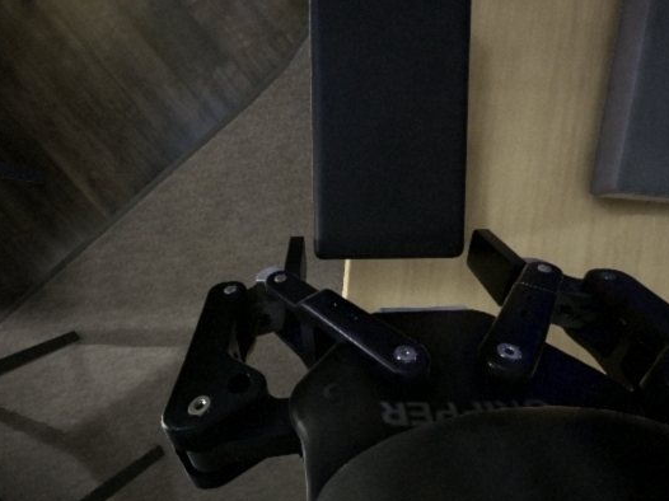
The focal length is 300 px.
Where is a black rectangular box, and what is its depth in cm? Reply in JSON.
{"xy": [364, 201], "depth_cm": 14.3}
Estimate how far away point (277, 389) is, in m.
0.98
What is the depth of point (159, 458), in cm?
96.6
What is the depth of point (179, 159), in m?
0.91
